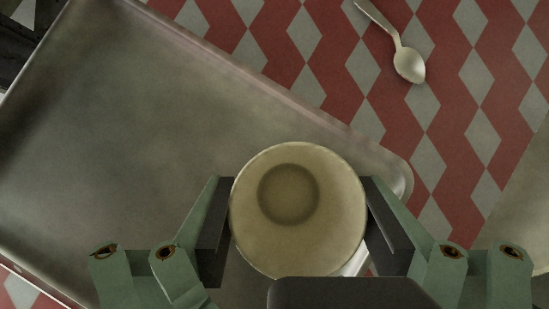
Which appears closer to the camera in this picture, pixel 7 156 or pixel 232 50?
pixel 7 156

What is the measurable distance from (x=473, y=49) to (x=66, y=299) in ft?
1.882

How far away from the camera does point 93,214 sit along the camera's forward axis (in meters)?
0.227

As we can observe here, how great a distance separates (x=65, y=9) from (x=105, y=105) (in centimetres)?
8.6

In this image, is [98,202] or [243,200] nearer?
[243,200]

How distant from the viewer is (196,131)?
9.07 inches

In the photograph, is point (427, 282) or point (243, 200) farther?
point (243, 200)

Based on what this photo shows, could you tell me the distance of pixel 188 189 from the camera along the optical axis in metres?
0.228

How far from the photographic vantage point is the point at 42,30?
2.381 ft

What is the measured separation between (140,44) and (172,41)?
0.103 ft

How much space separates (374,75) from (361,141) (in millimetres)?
162

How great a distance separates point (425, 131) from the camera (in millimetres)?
334

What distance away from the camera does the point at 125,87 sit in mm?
232

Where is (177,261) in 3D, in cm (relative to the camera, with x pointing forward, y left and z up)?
(8.0, 3.0, -3.3)

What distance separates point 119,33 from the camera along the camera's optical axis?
235mm

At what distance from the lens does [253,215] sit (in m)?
0.171

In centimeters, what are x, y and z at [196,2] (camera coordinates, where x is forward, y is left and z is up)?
(34.3, 10.3, 20.2)
